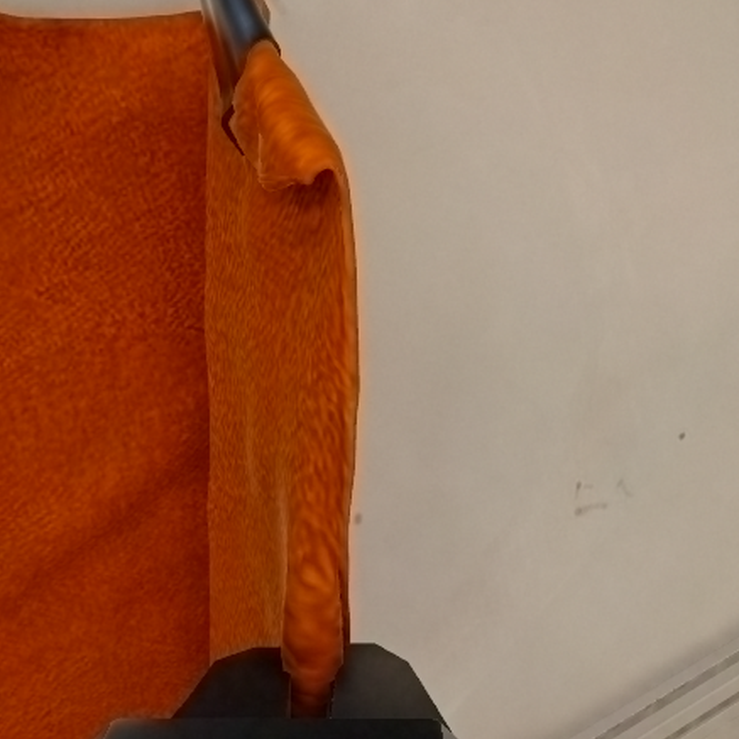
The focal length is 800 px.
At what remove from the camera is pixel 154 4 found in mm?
238

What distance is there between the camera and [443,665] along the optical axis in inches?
12.56

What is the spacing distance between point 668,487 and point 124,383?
24.3 centimetres

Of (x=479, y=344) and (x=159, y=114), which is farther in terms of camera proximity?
(x=479, y=344)

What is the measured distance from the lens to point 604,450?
13.36 inches

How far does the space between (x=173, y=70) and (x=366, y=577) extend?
0.615ft

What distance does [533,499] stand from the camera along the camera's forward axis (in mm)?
327

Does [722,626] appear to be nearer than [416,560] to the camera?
No

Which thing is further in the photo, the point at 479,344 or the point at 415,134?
the point at 479,344

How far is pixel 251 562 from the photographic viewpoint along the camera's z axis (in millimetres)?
173

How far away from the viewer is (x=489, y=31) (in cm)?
28.8

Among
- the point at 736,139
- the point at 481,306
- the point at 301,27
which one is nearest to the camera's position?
the point at 301,27

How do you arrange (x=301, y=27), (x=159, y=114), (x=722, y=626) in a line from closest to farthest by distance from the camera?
(x=159, y=114) < (x=301, y=27) < (x=722, y=626)

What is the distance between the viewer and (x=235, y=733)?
0.059 meters

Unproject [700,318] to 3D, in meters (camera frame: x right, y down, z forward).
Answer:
(0.145, -0.022, 0.352)

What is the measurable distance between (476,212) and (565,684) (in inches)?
8.14

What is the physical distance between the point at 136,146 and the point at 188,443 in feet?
0.306

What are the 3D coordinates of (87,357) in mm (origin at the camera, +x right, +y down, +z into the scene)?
(-86, -4, 241)

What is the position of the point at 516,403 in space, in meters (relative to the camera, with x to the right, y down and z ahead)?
(0.058, 0.013, 0.316)

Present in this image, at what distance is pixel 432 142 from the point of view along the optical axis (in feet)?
0.932

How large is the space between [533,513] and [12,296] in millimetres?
213

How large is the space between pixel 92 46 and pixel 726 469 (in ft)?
1.041

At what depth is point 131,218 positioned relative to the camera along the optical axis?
240 millimetres
